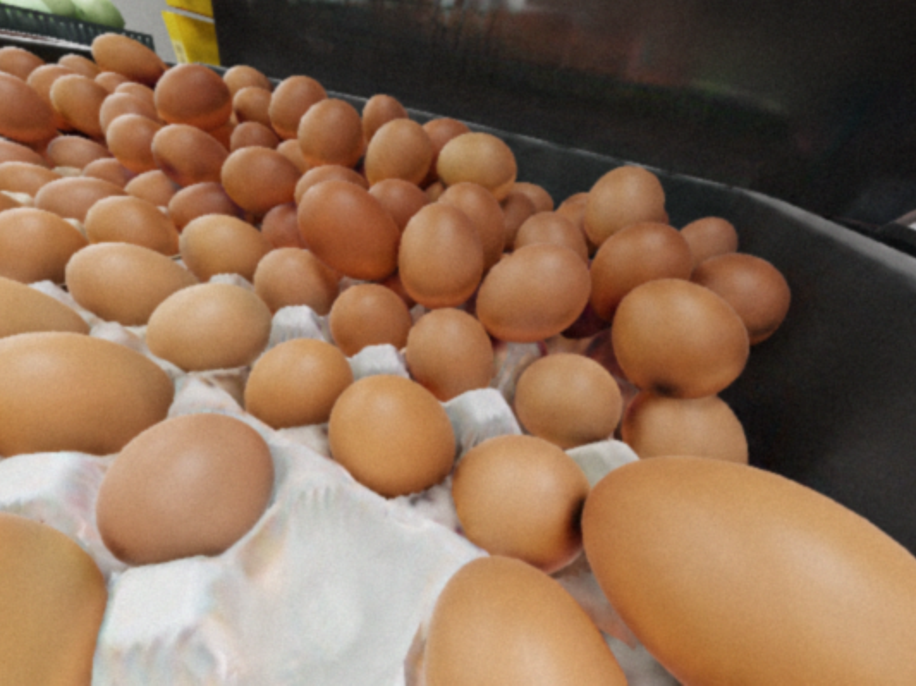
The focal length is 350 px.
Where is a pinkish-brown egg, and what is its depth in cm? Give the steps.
Pixel: (176, 463)
Edge pixels: (174, 417), (194, 556)
Size in the image = √((194 - 174)² + (556 - 417)²) = 140 px
Real size ≈ 3.5 cm
Depth = focal length · real size / size in the image = 350 · 3.5 / 140 = 8.8 cm
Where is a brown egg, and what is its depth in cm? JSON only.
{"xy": [225, 337], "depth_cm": 14.1}
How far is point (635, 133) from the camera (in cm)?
32.6
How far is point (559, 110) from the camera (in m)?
0.344
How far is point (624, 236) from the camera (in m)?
0.161
